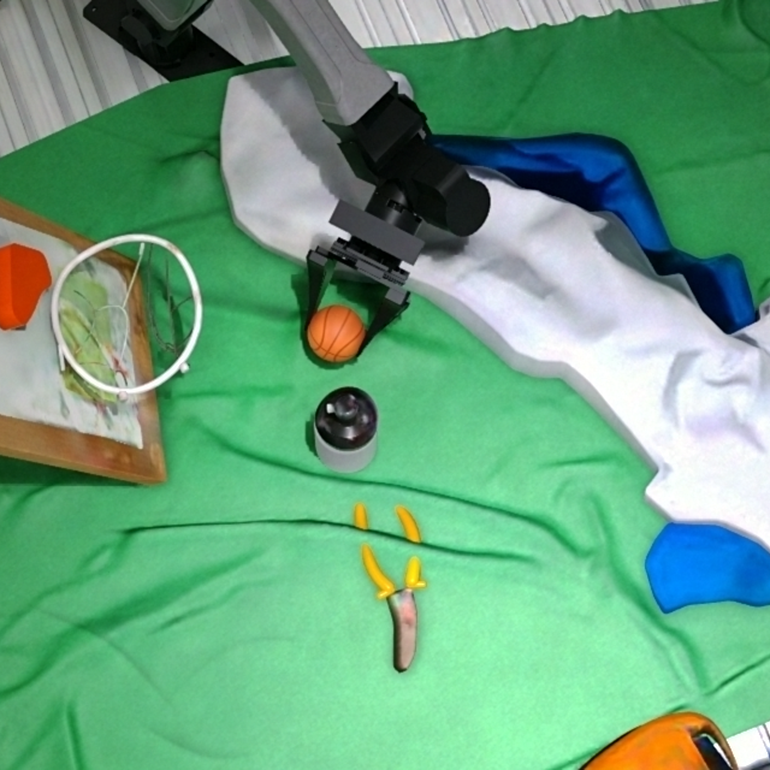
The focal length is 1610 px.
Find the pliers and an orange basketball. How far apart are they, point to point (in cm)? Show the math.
Pliers: pixel (406, 651), depth ≈ 162.6 cm
Orange basketball: pixel (343, 329), depth ≈ 163.6 cm
Gap in the image plane ≈ 33.3 cm
Depth gap = 163.6 - 162.6 = 1.0 cm
Total distance = √(gap in the image plane² + depth gap²) = √(33.3² + 1.0²) = 33.3 cm
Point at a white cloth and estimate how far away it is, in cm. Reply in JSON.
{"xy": [704, 407], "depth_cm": 168.8}
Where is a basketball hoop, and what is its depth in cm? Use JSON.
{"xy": [77, 394], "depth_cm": 154.5}
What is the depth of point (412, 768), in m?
1.601
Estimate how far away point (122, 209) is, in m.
1.762
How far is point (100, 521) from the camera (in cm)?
165.8
